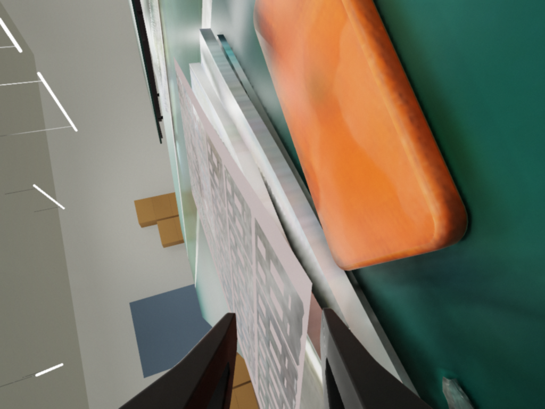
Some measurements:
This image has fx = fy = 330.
the camera and the orange phone @ (368, 218) less than 20 cm apart? (yes/no) yes
Which is nearer to the camera, would you say: the surface at (256, 62) or the surface at (205, 355)? the surface at (205, 355)
Depth reading at the surface at (497, 184)? I need it in cm. 9.5 cm
Which is at a greater distance from the camera, the surface at (319, 38) or the surface at (324, 185)? the surface at (324, 185)
what depth is the surface at (482, 296) at
I need it in cm. 10.8 cm
What's the z-distance of the surface at (231, 3) from the camera? I need it in cm. 28.7 cm
